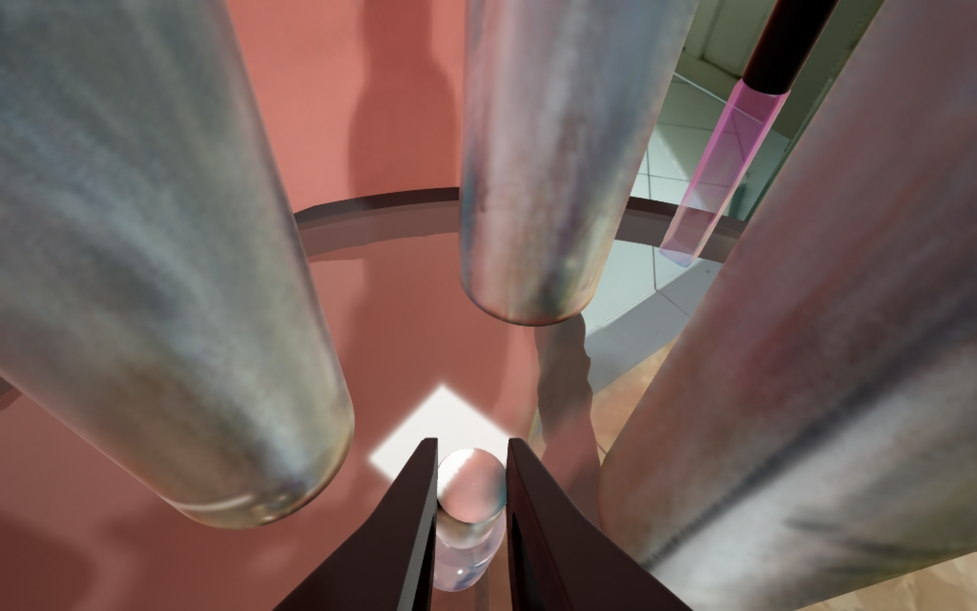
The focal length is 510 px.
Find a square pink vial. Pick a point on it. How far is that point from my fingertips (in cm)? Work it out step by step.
Where the fingertips would meet: pixel (472, 460), depth ≈ 11.0 cm
Square pink vial: pixel (703, 216), depth ≈ 22.8 cm
Forward = object depth - fingertip depth = 22.8 - 11.0 = 11.8 cm
Right of the fingertips ≈ 10.0 cm
Down from the fingertips ≈ -7.4 cm
Distance = √(forward² + right² + down²) = √(11.8² + 10.0² + (-7.4)²) = 17.1 cm
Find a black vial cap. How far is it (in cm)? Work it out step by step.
Position in the image: (791, 42)
Edges: (764, 27), (810, 53)
Size in pixels = √((810 - 764)² + (53 - 27)²) = 53 px
Real size ≈ 1.8 cm
Distance = focal length × real size / size in pixels = 510 × 1.8 / 53 = 17.3 cm
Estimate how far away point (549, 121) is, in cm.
14.6
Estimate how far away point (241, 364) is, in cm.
10.7
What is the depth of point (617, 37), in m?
0.127
